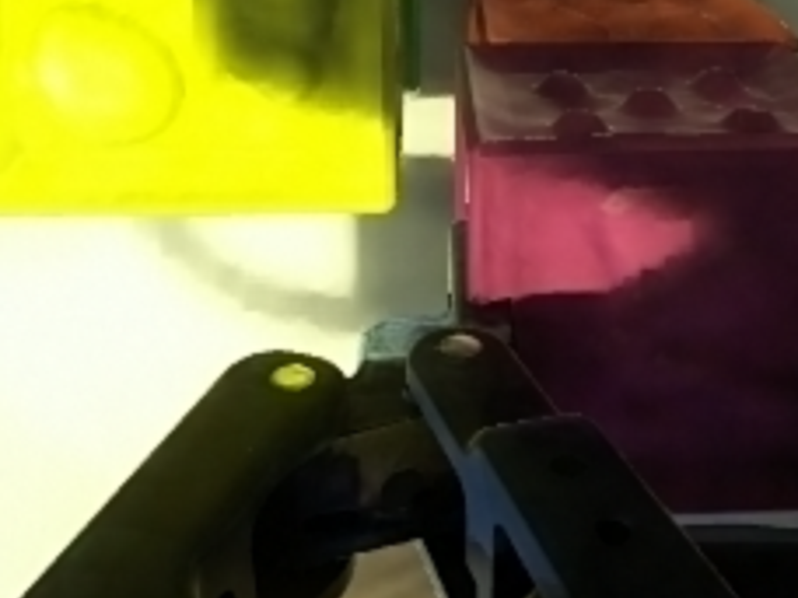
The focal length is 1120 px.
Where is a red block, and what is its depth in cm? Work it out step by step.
Location: (722, 12)
Edge pixels: (469, 3), (773, 16)
Span in the image = √((773 - 469)² + (16 - 3)²) = 304 px
True span ≈ 5.5 cm
Distance from the camera = focal length × true span / span in the image = 1120 × 5.5 / 304 = 20.3 cm
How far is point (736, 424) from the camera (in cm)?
15.0
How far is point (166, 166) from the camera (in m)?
0.138
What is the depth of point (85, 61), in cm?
13.1
